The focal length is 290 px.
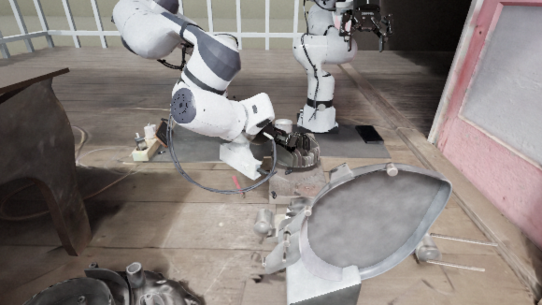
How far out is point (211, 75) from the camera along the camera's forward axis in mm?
583

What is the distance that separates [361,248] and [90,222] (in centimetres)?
70.4

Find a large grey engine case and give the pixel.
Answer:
[401, 207]

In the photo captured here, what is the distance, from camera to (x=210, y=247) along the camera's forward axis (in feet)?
2.34

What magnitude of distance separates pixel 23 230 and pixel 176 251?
16.61 inches

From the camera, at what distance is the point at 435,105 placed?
1633mm

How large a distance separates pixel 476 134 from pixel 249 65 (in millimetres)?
1890

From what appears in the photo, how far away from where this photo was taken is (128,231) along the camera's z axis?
0.76 m

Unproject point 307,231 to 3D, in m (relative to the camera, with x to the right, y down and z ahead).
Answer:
(0.066, 0.141, 0.518)

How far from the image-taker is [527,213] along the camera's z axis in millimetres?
717

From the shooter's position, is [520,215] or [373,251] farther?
[520,215]

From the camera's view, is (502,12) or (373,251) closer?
(373,251)

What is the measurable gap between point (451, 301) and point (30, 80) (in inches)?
34.22

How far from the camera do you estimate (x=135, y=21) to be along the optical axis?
0.68 m

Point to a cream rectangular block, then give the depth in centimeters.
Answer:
(153,146), 109.9 centimeters

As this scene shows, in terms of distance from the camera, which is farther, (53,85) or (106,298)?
(53,85)

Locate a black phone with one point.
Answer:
[375,137]

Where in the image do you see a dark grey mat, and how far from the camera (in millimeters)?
(333, 147), 1169 millimeters

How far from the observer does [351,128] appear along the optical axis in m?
1.33

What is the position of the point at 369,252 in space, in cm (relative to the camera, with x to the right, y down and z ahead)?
(18.3, 18.5, 54.0)

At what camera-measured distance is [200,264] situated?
0.67 metres
